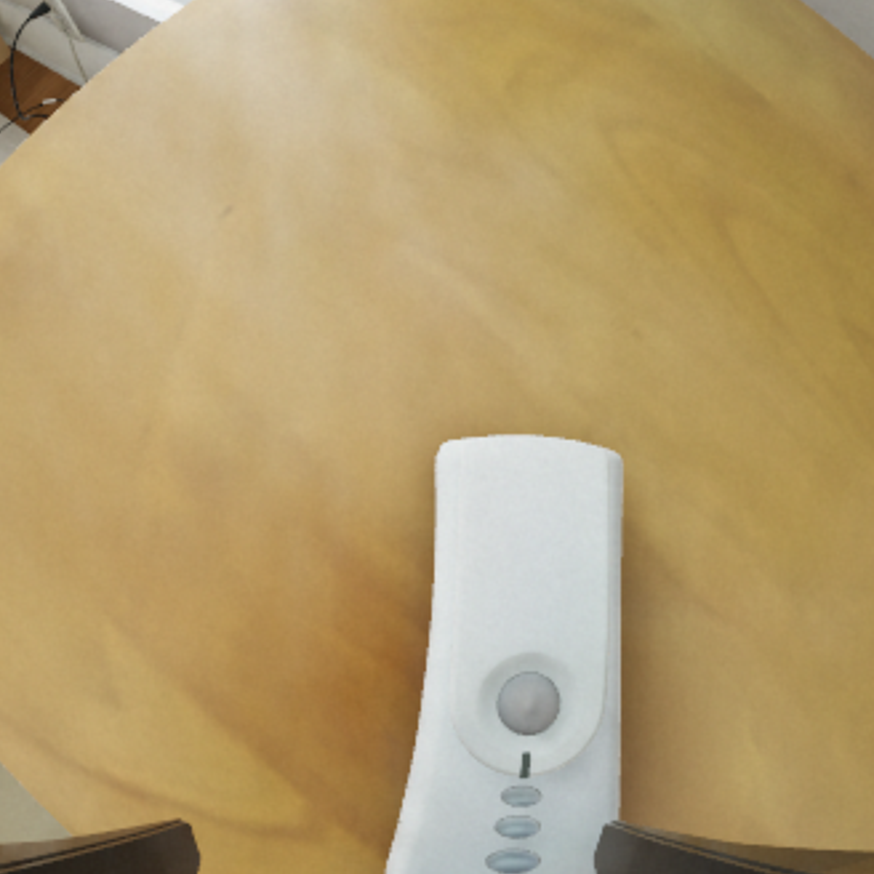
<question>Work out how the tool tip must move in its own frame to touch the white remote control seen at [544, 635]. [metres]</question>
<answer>Right: 0.033 m, up: 0.016 m and forward: 0.047 m</answer>
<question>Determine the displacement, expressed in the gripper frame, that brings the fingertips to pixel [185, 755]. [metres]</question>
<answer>Left: 0.062 m, down: 0.035 m and forward: 0.058 m</answer>
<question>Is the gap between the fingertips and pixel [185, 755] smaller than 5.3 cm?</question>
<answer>Nope</answer>
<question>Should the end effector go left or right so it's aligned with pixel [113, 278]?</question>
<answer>Left</answer>
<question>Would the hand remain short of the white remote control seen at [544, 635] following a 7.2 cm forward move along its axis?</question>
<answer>Nope</answer>
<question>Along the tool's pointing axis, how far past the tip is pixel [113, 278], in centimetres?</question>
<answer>12.8 cm</answer>
